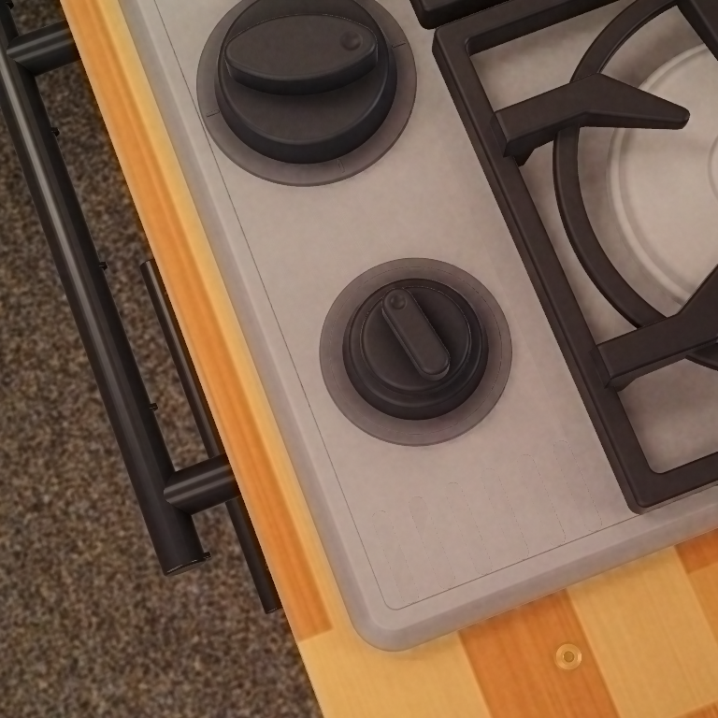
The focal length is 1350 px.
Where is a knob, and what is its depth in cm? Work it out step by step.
Position in the image: (386, 342)
Opposite edges: (350, 381), (480, 316)
Size in pixels = sqrt((480 - 350)^2 + (381 - 316)^2) = 145 px
Real size: about 3.6 cm
Depth = focal length * real size / size in pixels = 1350 * 3.6 / 145 = 33.5 cm
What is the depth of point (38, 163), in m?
0.426
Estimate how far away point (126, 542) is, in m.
0.877
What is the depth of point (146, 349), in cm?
90.6
